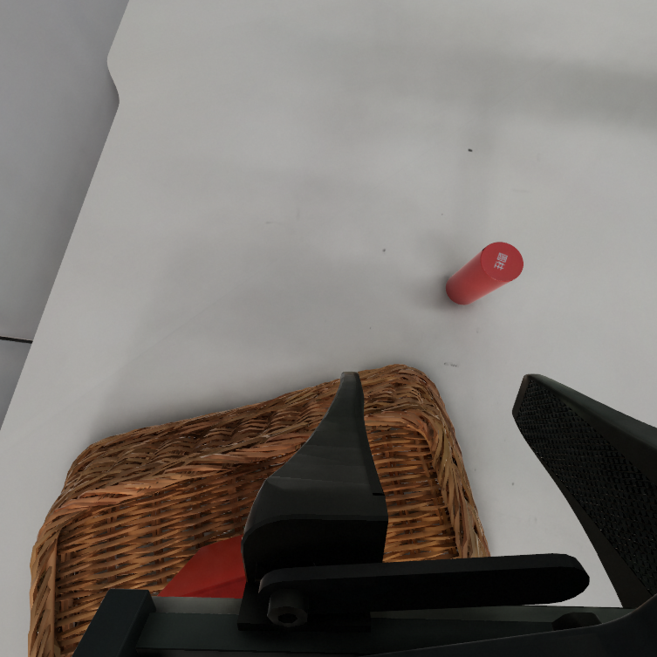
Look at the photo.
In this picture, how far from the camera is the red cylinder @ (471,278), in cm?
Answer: 21.6 cm
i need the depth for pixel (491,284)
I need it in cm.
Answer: 20.5 cm
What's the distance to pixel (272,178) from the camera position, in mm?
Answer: 282 mm
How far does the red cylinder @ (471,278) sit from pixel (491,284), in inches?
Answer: 0.6 in
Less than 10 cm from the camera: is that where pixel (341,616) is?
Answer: Yes
